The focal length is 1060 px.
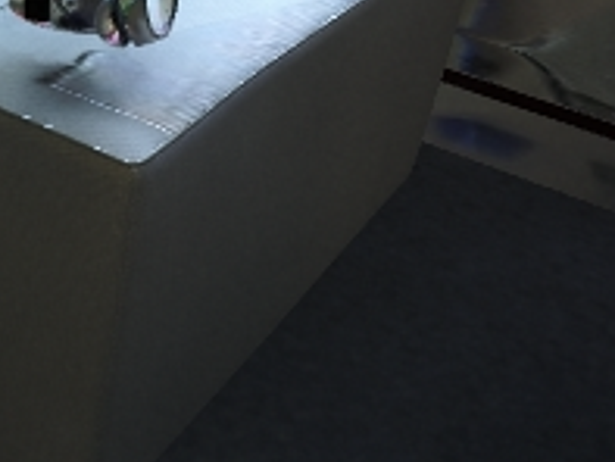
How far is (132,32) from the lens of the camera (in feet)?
2.77

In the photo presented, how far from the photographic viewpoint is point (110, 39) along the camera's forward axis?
0.85 metres

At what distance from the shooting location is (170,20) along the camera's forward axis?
2.961 feet

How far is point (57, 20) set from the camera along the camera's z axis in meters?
0.86

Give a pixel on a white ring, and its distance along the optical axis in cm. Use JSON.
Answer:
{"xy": [120, 20], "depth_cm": 84.8}

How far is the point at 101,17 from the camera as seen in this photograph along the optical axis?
2.768 ft

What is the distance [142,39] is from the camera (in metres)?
0.85
